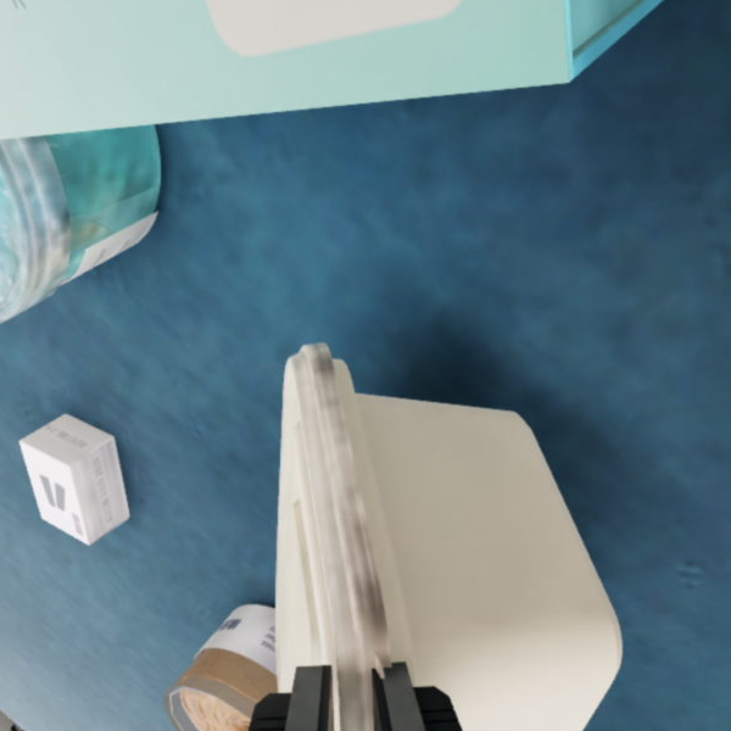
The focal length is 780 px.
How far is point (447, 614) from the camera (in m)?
0.17
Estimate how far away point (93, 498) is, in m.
0.39
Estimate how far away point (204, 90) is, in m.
0.13
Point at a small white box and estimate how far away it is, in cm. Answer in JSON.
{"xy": [71, 479], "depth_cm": 37.2}
